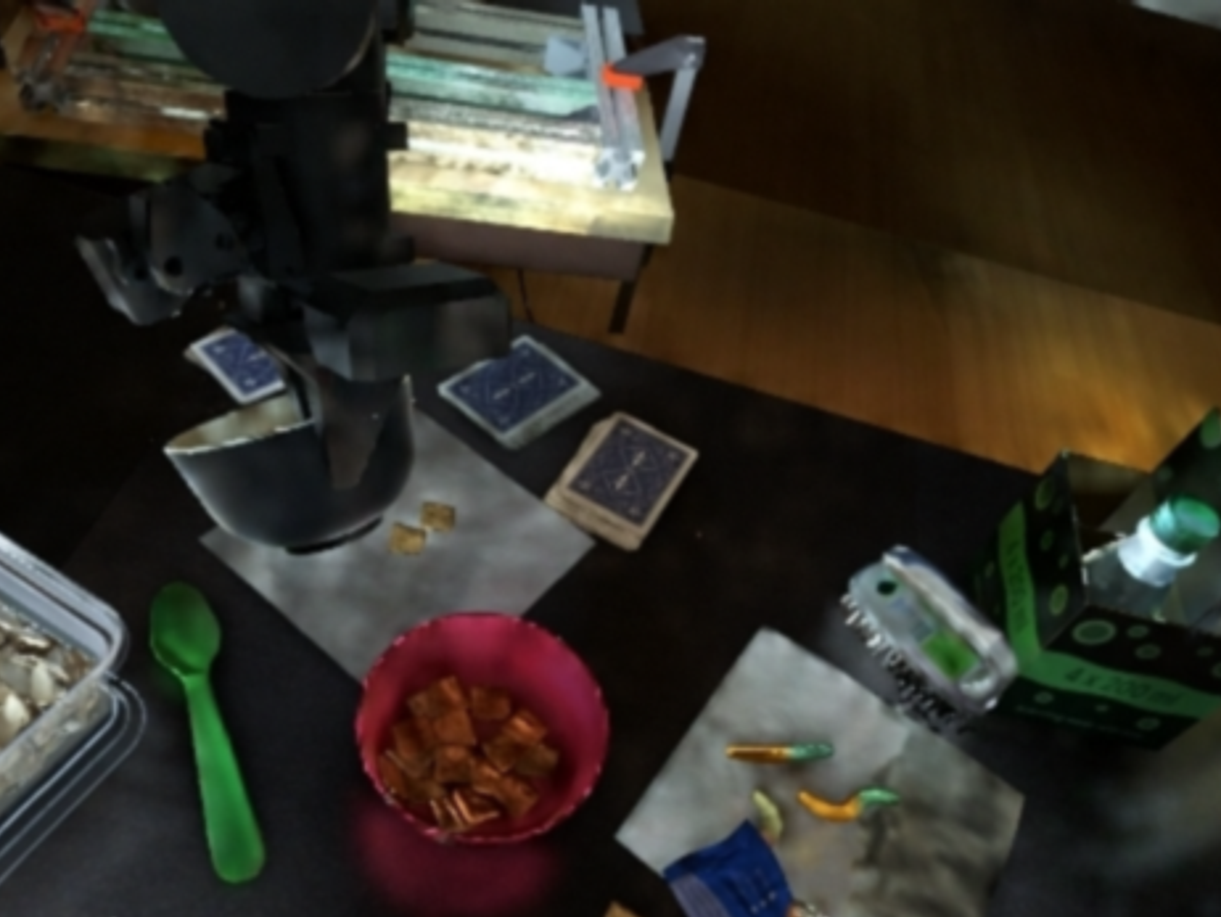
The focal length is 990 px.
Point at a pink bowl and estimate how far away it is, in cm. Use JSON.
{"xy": [540, 656], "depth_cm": 51.7}
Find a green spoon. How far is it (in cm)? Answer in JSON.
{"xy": [186, 630], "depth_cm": 51.6}
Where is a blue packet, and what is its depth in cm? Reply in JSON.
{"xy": [743, 907], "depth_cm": 40.7}
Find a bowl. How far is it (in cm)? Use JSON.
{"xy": [255, 450], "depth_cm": 40.4}
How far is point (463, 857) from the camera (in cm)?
47.2
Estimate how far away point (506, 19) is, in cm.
96.7
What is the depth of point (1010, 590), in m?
0.580
